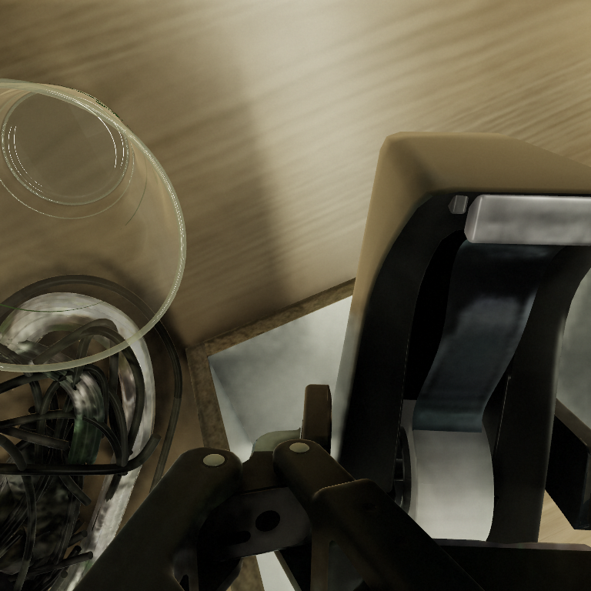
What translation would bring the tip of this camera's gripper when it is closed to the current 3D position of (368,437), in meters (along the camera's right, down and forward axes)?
(-0.021, 0.002, -0.029)

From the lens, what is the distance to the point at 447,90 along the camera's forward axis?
11.50 inches

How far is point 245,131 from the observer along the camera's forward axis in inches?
10.70

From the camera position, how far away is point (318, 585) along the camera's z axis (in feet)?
0.32

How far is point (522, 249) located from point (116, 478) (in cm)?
31.1

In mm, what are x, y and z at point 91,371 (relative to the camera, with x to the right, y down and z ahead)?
(-110, 41, 285)

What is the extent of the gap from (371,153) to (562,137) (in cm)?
12.9

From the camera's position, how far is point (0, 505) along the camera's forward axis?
0.33 metres

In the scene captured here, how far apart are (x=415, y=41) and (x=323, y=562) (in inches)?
10.21

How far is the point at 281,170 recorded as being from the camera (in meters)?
0.29

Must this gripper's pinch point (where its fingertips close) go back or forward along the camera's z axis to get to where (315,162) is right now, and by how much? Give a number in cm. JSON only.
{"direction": "forward", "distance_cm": 12.4}

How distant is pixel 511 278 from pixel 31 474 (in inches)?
11.54

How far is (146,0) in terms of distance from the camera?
23.1 centimetres

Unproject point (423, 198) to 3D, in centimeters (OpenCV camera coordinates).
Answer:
(2.0, -1.5, 8.4)

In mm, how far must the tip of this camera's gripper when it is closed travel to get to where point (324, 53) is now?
185

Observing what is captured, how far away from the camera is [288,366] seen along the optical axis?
0.34m

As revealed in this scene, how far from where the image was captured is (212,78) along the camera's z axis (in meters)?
0.26

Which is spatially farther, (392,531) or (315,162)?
(315,162)

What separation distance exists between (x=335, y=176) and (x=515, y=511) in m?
0.20

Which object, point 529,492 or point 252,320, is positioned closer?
point 529,492

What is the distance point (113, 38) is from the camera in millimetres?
235

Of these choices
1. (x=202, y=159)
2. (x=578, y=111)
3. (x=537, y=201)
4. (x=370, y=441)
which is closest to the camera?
(x=537, y=201)

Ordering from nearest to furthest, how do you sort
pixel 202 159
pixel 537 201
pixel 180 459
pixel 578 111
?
pixel 537 201
pixel 180 459
pixel 202 159
pixel 578 111

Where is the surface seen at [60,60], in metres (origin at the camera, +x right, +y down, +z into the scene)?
(-0.104, -0.104, 0.233)

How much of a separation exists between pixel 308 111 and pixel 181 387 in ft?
0.58

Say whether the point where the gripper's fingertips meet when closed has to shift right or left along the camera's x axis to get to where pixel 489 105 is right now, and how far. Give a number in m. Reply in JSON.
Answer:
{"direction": "right", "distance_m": 0.072}

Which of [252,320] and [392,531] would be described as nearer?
[392,531]
